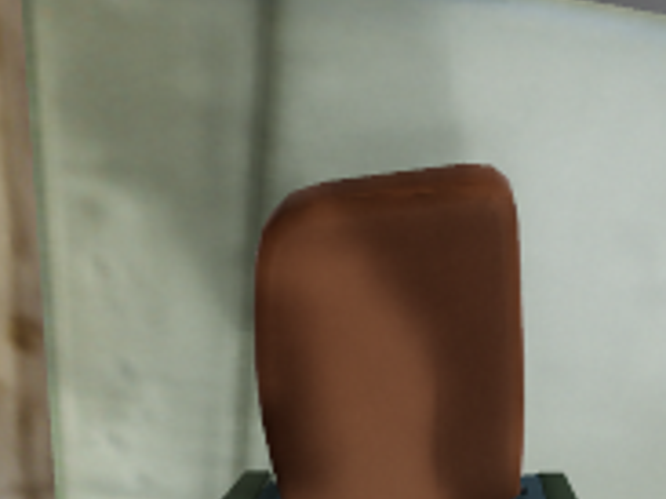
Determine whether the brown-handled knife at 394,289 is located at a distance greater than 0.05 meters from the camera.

Yes.

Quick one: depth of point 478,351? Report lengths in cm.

It's roughly 7.9 centimeters from the lens.

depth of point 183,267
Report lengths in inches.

5.5 inches.

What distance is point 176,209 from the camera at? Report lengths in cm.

It's about 13.4 centimeters away.

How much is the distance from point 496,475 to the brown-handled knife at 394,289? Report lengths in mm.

Looks like 26 millimeters.

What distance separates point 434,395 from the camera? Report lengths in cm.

The depth is 8.2 centimeters.

